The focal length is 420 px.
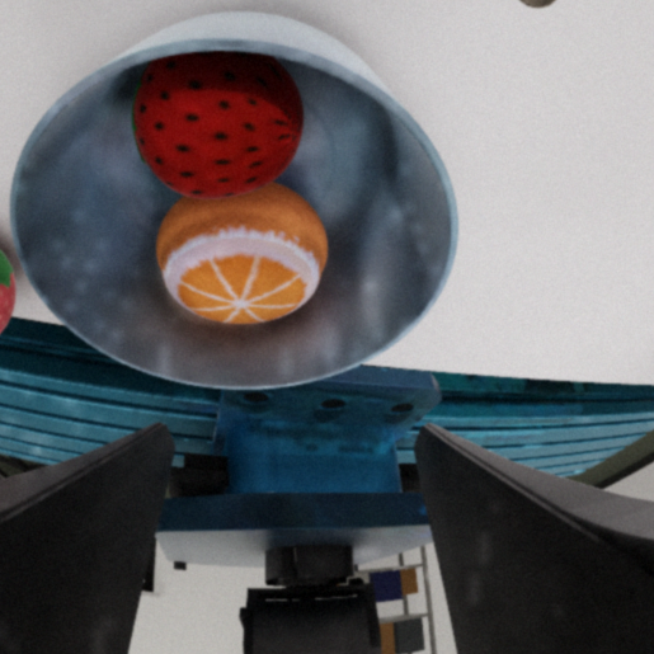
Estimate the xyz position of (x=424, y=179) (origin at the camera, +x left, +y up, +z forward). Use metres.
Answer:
(-0.025, 0.037, 0.101)

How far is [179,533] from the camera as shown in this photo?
207mm

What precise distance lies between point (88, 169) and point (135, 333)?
58 millimetres

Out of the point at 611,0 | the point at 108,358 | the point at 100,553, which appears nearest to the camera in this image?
the point at 100,553

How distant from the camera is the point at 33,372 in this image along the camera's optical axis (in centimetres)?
23.6

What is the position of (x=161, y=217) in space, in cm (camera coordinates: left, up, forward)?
(6.1, 4.0, 14.4)

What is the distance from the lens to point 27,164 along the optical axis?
0.221 ft

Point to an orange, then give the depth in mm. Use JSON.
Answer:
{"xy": [243, 257], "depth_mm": 112}

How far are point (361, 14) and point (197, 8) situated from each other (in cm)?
4.7

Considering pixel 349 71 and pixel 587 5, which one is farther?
pixel 587 5

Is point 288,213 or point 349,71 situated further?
point 288,213

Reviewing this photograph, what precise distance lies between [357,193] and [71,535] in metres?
0.133

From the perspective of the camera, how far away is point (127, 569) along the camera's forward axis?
0.072 m

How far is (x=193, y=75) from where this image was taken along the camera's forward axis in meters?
0.074

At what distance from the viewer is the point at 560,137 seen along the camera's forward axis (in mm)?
130

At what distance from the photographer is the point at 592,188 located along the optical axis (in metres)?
0.149

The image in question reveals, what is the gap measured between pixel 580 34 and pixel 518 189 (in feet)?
0.220

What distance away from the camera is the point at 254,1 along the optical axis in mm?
90
